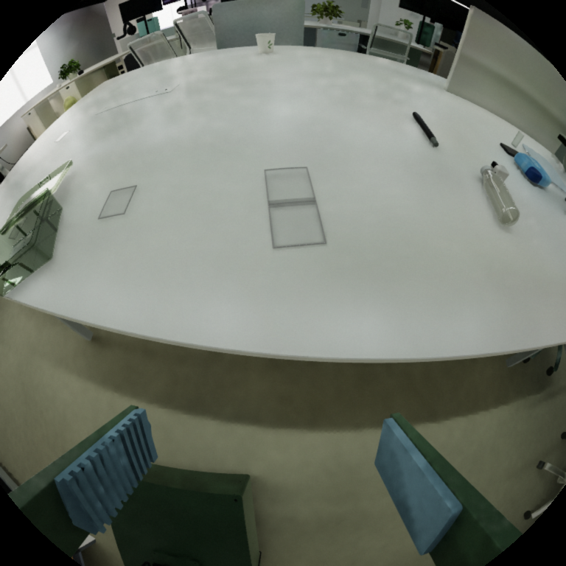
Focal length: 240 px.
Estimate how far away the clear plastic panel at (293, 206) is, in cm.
25.0
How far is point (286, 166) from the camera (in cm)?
27.0
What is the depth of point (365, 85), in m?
0.433
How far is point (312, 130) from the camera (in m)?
0.310
